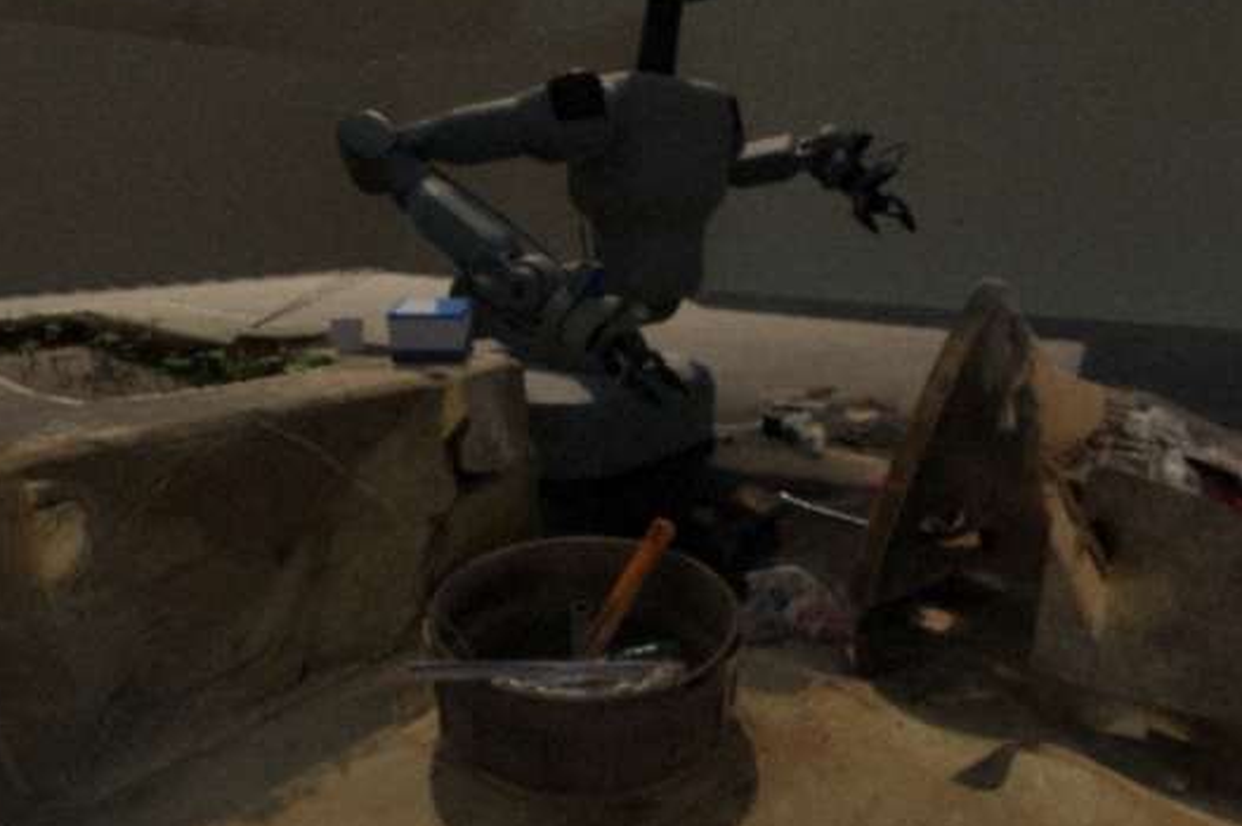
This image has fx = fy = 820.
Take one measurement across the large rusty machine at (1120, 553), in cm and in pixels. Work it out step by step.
Real size ~ 40.5 cm
Edge pixels: (1074, 684), (1173, 403)
Size in the image = sqrt((1173 - 1074)**2 + (684 - 403)**2) = 298 px
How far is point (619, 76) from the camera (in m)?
1.39
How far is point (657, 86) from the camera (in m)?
1.38
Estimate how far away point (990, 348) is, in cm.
102.8
